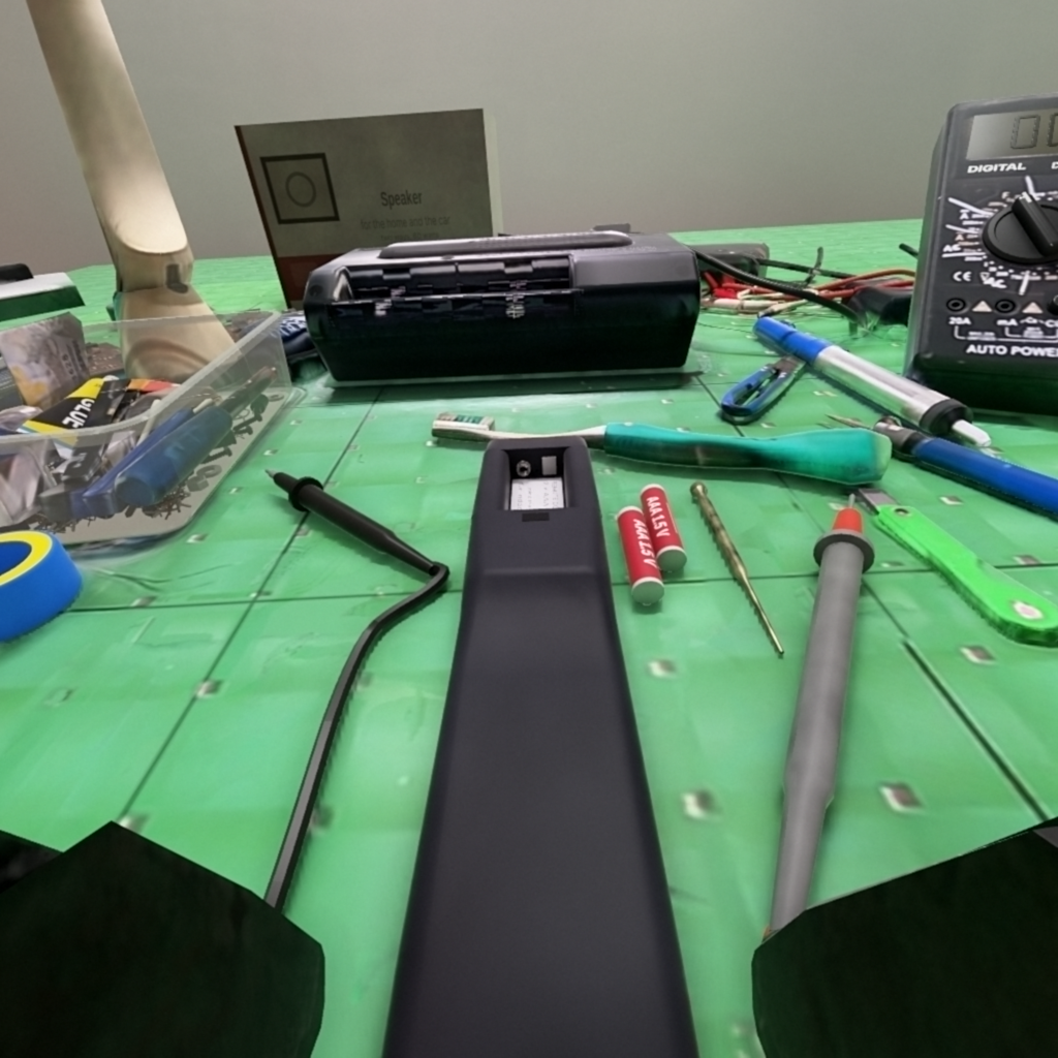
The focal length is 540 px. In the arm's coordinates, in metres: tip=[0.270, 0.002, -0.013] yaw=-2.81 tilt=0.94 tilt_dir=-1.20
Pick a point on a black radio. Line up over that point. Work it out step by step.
Black radio: pixel (508, 307)
Going straight down, the gripper lands at: (536, 967)
Offset right in the picture ≈ -0.012 m
Offset up in the picture ≈ 0.298 m
Picture right, in the arm's axes = (cos(yaw), sin(yaw)) = (cos(-2.81), sin(-2.81)) = (-0.946, -0.326)
Picture up, in the arm's axes = (-sin(yaw), cos(yaw)) = (0.326, -0.946)
Move = offset right × picture right + offset up × picture up = -0.012 × (-0.946, -0.326) + 0.298 × (0.326, -0.946) = (0.108, -0.278) m
New position = tip + move = (0.270, 0.002) + (0.108, -0.278) = (0.378, -0.276) m
Distance to move = √(0.108² + (-0.278)²) = 0.298 m
Lined up already (within 0.02 m)? 0.298 ≥ 0.02, so no
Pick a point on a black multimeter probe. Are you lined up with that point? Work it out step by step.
Black multimeter probe: pixel (320, 503)
Going straight down, the gripper lands at: (536, 967)
Offset right in the picture ≈ -0.083 m
Offset up in the picture ≈ 0.149 m
Picture right, in the arm's axes = (cos(yaw), sin(yaw)) = (cos(-2.81), sin(-2.81)) = (-0.946, -0.326)
Picture up, in the arm's axes = (-sin(yaw), cos(yaw)) = (0.326, -0.946)
Move = offset right × picture right + offset up × picture up = -0.083 × (-0.946, -0.326) + 0.149 × (0.326, -0.946) = (0.127, -0.114) m
New position = tip + move = (0.270, 0.002) + (0.127, -0.114) = (0.397, -0.112) m
Distance to move = √(0.127² + (-0.114)²) = 0.171 m
Lined up (within 0.02 m)? 0.171 ≥ 0.02, so no
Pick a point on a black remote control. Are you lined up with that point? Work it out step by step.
Black remote control: pixel (549, 771)
Going straight down, the gripper lands at: (536, 967)
Offset right in the picture ≈ 0.003 m
Offset up in the picture ≈ 0.034 m
Picture right, in the arm's axes = (cos(yaw), sin(yaw)) = (cos(-2.81), sin(-2.81)) = (-0.946, -0.326)
Picture up, in the arm's axes = (-sin(yaw), cos(yaw)) = (0.326, -0.946)
Move = offset right × picture right + offset up × picture up = 0.003 × (-0.946, -0.326) + 0.034 × (0.326, -0.946) = (0.008, -0.033) m
New position = tip + move = (0.270, 0.002) + (0.008, -0.033) = (0.278, -0.031) m
Distance to move = √(0.008² + (-0.033)²) = 0.034 m
Lined up (within 0.02 m)? 0.034 ≥ 0.02, so no
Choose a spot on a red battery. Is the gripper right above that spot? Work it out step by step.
Red battery: pixel (642, 589)
Going straight down, the gripper lands at: (536, 967)
Offset right in the picture ≈ 0.033 m
Offset up in the picture ≈ 0.096 m
Picture right, in the arm's axes = (cos(yaw), sin(yaw)) = (cos(-2.81), sin(-2.81)) = (-0.946, -0.326)
Picture up, in the arm's axes = (-sin(yaw), cos(yaw)) = (0.326, -0.946)
Move = offset right × picture right + offset up × picture up = 0.033 × (-0.946, -0.326) + 0.096 × (0.326, -0.946) = (0.000, -0.102) m
New position = tip + move = (0.270, 0.002) + (0.000, -0.102) = (0.270, -0.100) m
Distance to move = √(0.000² + (-0.102)²) = 0.102 m
Lined up (within 0.02 m)? 0.102 ≥ 0.02, so no
